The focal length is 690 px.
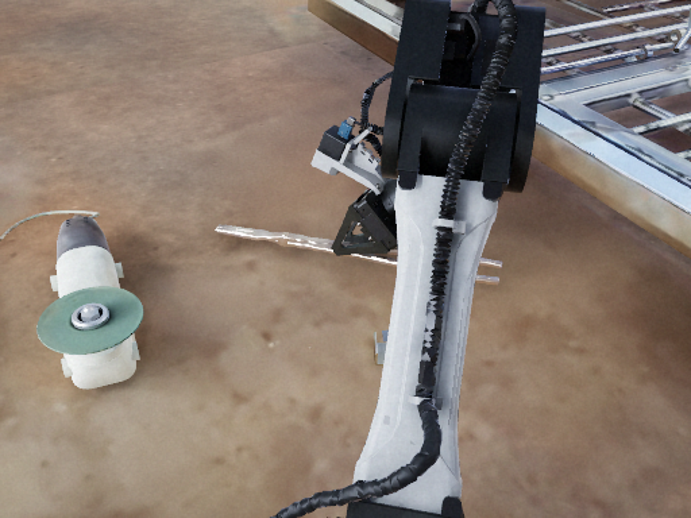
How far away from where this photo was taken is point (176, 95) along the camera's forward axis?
122.3 cm

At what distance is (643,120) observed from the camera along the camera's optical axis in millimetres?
1206

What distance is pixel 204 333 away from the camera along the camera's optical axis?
0.739 meters

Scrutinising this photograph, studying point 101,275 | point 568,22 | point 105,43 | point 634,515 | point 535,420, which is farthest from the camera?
point 568,22

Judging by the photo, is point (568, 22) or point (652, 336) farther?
point (568, 22)

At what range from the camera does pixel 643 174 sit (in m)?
0.764

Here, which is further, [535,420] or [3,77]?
[3,77]

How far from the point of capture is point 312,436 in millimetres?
633

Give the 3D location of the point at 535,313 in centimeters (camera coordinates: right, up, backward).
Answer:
(21.5, -6.2, -78.2)

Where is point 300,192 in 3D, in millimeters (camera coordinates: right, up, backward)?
(-64, 95, -978)

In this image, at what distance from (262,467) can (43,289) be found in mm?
361

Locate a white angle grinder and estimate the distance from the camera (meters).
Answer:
[101, 350], 0.592 meters

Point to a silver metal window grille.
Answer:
(585,153)

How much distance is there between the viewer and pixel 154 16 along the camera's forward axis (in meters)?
1.550

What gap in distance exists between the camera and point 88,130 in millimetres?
1105

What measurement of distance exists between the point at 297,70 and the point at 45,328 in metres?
0.854

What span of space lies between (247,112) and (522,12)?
0.792 m

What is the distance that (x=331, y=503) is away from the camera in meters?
0.369

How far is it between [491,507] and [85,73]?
1.081 metres
